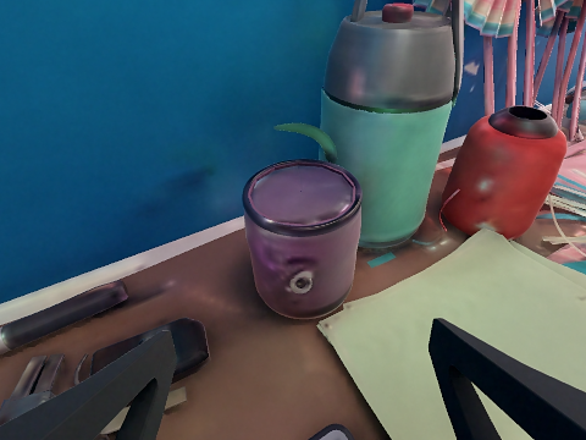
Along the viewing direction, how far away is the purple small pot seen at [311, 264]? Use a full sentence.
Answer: The estimated depth of the purple small pot seen at [311, 264] from the camera is 175 mm.
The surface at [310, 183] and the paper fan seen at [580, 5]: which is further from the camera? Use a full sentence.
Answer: As for the surface at [310, 183] and the paper fan seen at [580, 5], the farther away is the paper fan seen at [580, 5].
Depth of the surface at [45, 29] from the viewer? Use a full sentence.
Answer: The depth of the surface at [45, 29] is 167 mm.
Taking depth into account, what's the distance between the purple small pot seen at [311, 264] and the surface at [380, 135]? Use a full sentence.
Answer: Between the purple small pot seen at [311, 264] and the surface at [380, 135], the distance is 90 mm.
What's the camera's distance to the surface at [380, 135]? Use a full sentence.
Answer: From the viewpoint of this photo, the surface at [380, 135] is 196 mm away.
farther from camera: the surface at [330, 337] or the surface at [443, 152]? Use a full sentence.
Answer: Of the surface at [330, 337] and the surface at [443, 152], the one with the larger depth is the surface at [443, 152].
